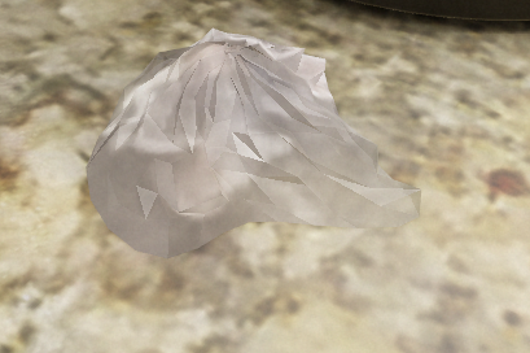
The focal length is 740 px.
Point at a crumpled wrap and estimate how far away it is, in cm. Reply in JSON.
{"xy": [192, 122], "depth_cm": 16.0}
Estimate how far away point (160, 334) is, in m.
0.144
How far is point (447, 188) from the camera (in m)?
0.170
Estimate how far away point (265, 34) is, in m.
0.213
